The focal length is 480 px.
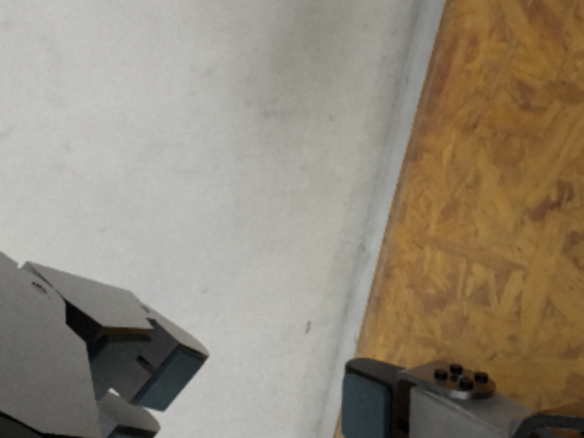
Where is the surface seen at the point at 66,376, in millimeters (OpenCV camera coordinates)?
(-35, 24, 75)

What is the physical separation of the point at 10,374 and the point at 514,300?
414mm

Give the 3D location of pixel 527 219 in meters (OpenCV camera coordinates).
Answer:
(0.191, -0.001, 0.393)

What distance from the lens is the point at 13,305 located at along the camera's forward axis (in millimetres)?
82

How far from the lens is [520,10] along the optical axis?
0.380m

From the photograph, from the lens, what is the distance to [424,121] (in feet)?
1.520

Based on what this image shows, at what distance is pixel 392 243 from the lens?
1.670ft

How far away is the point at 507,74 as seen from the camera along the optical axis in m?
0.394

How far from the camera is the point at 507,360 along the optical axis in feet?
1.370

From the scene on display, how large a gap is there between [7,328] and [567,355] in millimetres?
408

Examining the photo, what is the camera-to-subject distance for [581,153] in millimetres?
355

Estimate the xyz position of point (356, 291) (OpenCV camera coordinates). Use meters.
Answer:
(0.073, 0.080, 0.544)

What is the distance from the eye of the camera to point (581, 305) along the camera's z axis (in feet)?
1.201

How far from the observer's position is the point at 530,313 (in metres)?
0.398

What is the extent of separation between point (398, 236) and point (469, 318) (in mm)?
106
